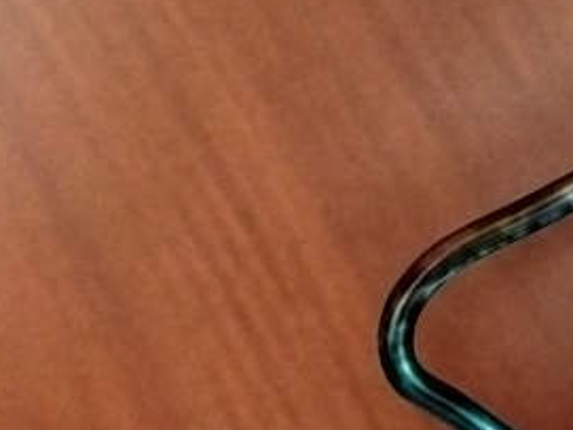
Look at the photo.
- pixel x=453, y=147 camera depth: 26 centimeters
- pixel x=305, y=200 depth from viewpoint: 26 centimeters
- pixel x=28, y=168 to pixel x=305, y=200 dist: 6 centimeters
